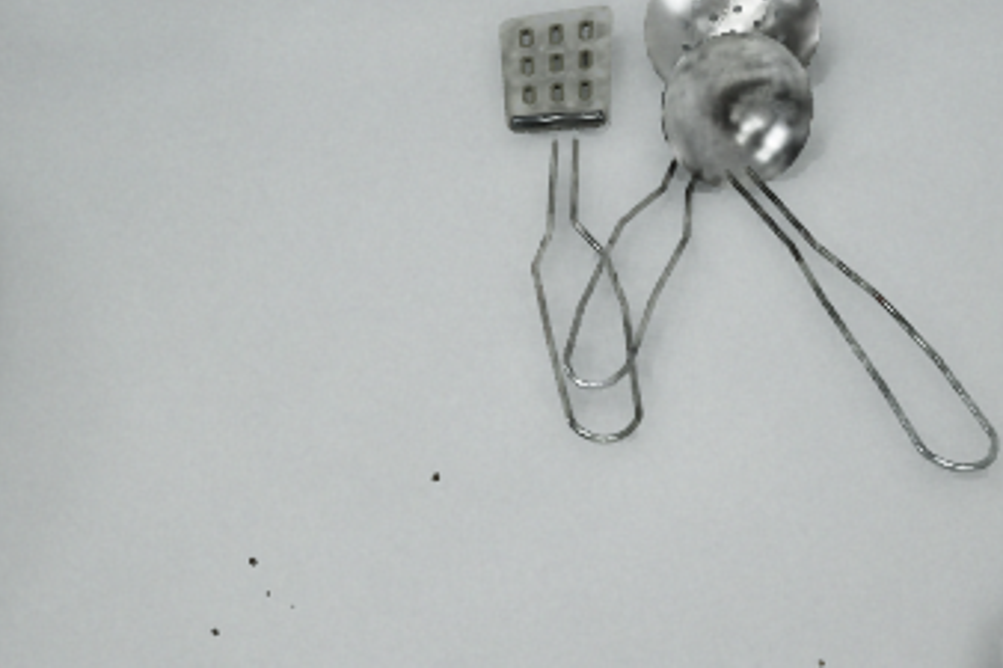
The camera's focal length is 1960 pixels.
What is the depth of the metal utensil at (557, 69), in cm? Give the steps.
True size ≈ 2.9 cm
Edges: (501, 73), (610, 66)
Size in pixels = sqrt((610 - 501)^2 + (73 - 66)^2) = 109 px
Depth = focal length * true size / size in pixels = 1960 * 2.9 / 109 = 52.1 cm
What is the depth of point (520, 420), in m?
0.43
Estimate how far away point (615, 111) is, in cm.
51.1
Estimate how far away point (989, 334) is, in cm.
43.9
